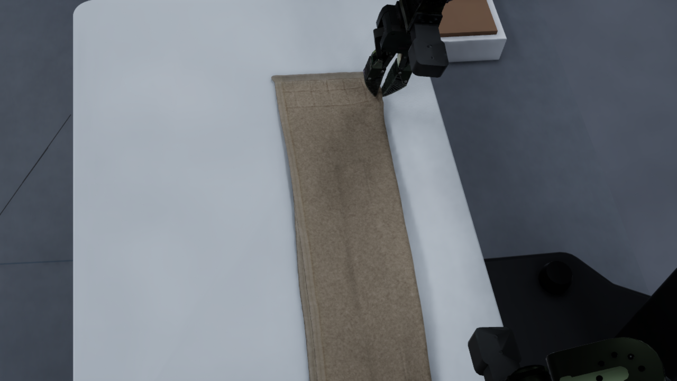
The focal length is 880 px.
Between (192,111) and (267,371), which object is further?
(192,111)

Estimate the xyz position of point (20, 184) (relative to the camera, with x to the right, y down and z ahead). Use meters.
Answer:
(-0.808, -0.014, 2.236)

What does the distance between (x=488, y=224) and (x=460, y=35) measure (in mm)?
600

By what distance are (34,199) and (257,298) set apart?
1.165m

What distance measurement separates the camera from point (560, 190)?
7.973ft

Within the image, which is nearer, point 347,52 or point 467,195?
point 347,52

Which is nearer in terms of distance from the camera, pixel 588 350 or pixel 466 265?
pixel 588 350

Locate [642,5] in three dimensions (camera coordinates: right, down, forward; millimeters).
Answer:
(1006, -613, 2910)

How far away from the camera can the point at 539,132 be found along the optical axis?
2.542 meters

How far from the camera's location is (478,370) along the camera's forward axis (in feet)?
3.246

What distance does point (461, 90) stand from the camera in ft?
8.521

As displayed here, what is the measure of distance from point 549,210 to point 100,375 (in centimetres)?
152.2

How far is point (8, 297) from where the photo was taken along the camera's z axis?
2.059m

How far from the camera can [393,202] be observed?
1351 millimetres

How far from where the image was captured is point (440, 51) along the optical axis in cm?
125.0

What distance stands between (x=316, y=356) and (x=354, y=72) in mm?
531

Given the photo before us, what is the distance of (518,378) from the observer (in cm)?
90.3
